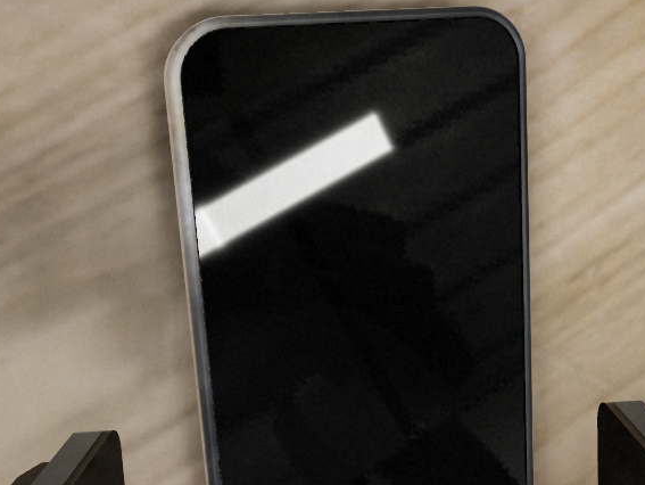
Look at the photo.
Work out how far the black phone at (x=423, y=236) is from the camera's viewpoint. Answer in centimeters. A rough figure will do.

18 cm

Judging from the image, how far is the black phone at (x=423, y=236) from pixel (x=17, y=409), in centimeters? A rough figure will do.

10 cm

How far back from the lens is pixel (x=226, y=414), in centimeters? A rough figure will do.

17 cm

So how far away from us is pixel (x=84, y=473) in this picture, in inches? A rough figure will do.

5 in

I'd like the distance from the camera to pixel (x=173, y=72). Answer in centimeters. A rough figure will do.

16 cm

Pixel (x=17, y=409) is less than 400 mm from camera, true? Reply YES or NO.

YES

